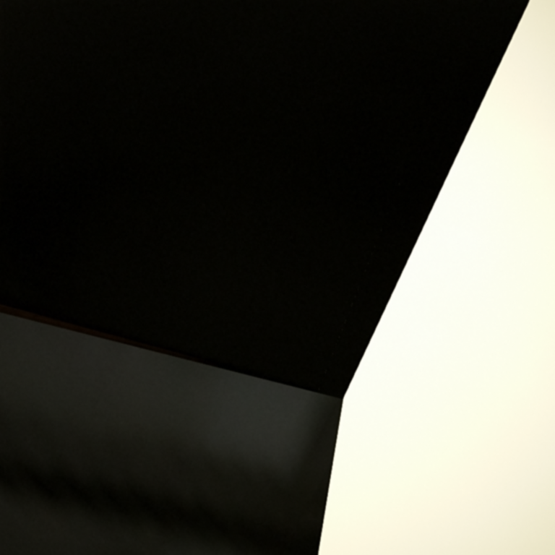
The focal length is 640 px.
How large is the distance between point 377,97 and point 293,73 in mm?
274

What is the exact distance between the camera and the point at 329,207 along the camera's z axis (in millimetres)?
2435

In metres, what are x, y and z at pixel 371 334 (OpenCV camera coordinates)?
(0.438, 0.265, 3.005)

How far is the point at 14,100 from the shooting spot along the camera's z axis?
7.813ft

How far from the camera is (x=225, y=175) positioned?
2.428 meters

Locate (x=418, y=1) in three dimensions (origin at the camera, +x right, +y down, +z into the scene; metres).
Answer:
(0.383, -0.753, 1.750)

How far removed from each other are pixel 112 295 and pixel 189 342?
48.8 centimetres

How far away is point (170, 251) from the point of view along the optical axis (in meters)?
2.877

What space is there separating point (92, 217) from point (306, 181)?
1.030 m

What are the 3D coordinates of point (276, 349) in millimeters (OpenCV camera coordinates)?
(-6, 371, 3310)

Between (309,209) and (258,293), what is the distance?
0.643m

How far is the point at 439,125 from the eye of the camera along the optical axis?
6.694ft

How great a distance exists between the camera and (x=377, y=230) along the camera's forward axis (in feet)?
8.097

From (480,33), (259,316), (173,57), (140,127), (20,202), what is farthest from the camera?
(259,316)

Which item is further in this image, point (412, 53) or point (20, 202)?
point (20, 202)

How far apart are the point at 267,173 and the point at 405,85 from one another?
0.628 meters

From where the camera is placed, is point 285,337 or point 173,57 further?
point 285,337

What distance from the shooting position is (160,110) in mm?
2256

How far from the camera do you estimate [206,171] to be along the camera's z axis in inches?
95.93

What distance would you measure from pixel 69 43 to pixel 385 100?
1.058m

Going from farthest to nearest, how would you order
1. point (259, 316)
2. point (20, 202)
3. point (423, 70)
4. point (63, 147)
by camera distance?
point (259, 316), point (20, 202), point (63, 147), point (423, 70)

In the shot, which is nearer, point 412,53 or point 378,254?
point 412,53

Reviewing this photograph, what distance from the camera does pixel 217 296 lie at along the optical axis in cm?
306.3
